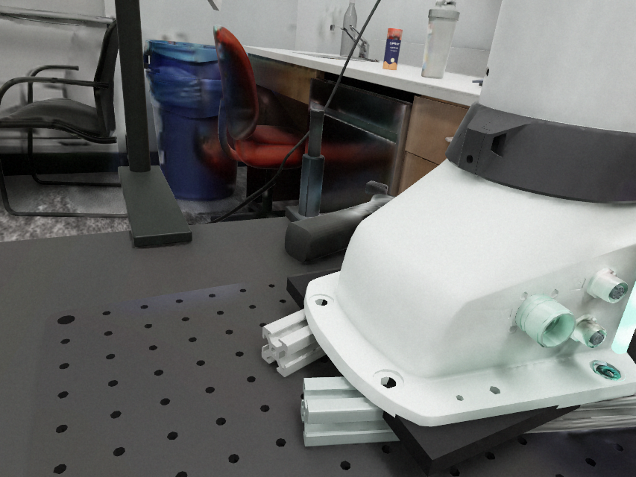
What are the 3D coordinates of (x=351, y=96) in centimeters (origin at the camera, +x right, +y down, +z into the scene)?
(11.1, -46.4, 143.3)

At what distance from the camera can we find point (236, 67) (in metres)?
1.740

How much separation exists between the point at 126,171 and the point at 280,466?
515mm

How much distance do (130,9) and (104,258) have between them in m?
0.320

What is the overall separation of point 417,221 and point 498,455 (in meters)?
0.135

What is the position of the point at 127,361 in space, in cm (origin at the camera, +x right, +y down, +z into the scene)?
(-11.9, 7.8, 28.0)

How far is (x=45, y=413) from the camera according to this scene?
0.240 m

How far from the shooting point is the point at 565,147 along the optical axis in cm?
21.9

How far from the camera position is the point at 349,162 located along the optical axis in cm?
149.1

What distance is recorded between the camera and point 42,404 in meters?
0.245

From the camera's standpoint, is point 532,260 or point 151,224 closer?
point 532,260

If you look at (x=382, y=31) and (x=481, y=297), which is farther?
(x=382, y=31)

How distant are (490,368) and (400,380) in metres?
0.053

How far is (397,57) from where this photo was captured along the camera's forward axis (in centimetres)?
156.3

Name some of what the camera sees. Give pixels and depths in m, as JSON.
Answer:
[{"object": "grey shaker bottle", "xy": [446, 18], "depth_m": 1.268}, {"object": "spray can", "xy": [390, 50], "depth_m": 1.547}, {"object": "orange chair", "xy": [236, 63], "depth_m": 1.732}, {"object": "black chair", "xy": [106, 83], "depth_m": 2.047}]

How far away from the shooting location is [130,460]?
21.8cm

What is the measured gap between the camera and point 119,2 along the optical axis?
1.752ft

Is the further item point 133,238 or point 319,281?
point 133,238
